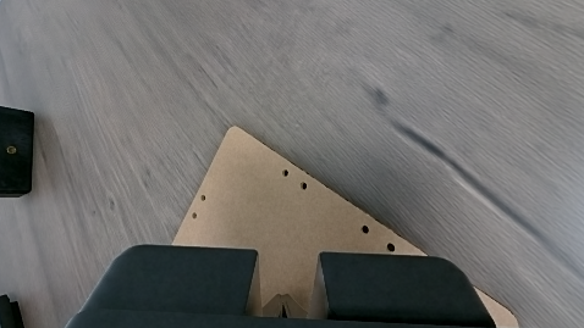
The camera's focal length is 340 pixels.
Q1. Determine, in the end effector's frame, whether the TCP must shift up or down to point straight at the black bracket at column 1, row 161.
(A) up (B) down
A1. (B)

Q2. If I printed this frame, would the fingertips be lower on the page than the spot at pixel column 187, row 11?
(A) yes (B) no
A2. (A)

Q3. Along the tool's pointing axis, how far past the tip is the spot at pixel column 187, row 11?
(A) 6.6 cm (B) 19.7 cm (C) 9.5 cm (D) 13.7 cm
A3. (D)

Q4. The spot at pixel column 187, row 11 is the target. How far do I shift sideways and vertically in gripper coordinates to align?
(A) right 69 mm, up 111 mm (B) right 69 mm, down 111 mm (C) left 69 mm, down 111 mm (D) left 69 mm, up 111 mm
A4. (D)

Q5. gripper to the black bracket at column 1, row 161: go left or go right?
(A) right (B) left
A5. (B)

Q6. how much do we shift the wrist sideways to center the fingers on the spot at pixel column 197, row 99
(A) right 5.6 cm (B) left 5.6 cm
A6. (B)

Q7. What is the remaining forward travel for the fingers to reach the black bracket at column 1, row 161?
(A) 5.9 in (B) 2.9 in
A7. (A)

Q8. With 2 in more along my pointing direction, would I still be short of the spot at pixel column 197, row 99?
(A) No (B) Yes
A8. (B)

